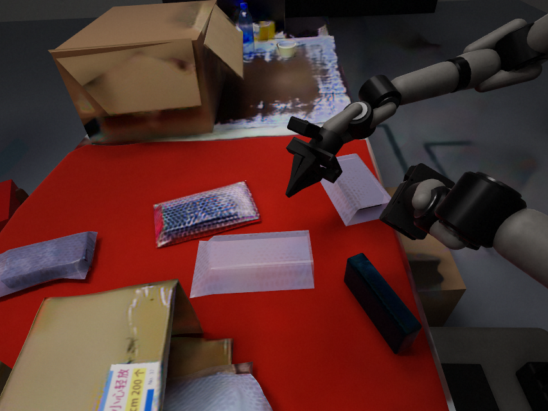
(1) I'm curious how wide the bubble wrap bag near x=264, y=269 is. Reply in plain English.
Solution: roughly 11.5 centimeters
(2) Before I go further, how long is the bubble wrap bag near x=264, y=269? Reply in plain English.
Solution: 23.5 centimeters, roughly.
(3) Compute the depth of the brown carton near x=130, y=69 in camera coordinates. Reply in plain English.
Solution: Around 88.3 centimeters.
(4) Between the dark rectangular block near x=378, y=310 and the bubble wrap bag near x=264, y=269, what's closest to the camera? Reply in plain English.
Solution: The nearer one is the dark rectangular block.
